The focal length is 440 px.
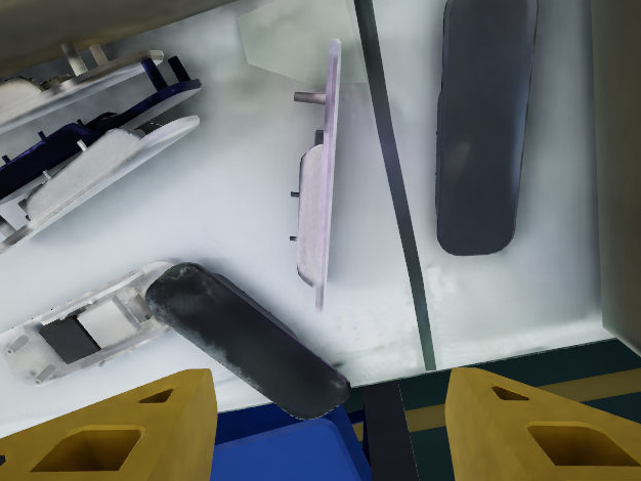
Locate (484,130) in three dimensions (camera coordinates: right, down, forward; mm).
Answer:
(60, -40, 159)

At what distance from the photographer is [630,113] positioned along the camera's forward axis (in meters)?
0.145

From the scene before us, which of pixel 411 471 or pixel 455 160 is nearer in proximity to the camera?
pixel 455 160

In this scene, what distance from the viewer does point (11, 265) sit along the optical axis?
0.647 ft

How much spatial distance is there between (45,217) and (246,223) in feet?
0.240

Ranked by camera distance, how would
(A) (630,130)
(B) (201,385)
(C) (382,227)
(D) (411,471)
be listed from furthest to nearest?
1. (D) (411,471)
2. (C) (382,227)
3. (A) (630,130)
4. (B) (201,385)

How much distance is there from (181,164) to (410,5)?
0.346ft

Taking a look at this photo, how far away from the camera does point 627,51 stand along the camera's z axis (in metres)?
0.139

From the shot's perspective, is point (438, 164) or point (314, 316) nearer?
point (438, 164)

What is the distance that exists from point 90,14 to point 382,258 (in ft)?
0.444

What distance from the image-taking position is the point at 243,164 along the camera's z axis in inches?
7.01

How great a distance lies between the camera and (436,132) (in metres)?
0.171

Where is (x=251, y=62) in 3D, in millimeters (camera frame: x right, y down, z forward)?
(-26, -66, 163)

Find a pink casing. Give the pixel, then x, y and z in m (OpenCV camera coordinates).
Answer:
[313,271], at (-0.002, 0.012, 0.162)

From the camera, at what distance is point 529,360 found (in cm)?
116.1

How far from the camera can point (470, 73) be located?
0.496ft

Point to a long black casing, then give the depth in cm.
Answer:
[500, 102], 15.5 cm

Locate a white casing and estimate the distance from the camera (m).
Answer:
(85, 166), 0.148 m

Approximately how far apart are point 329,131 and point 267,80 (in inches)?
1.65

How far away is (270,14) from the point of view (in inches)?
6.19
